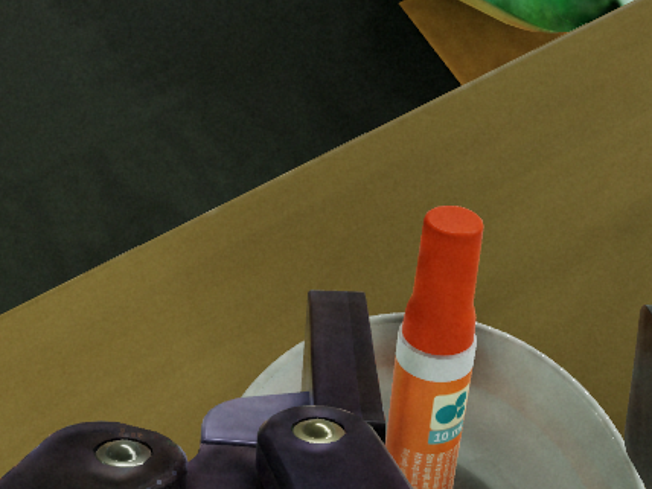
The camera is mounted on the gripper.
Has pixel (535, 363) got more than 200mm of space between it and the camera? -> yes
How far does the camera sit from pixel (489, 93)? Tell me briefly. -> Roughly 414mm.
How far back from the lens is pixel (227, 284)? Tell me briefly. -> Around 379mm.
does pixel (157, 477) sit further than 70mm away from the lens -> yes
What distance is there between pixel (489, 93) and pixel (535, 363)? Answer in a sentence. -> It's about 158mm.
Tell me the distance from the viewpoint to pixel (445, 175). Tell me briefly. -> Estimated at 400mm.
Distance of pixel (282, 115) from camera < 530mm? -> no
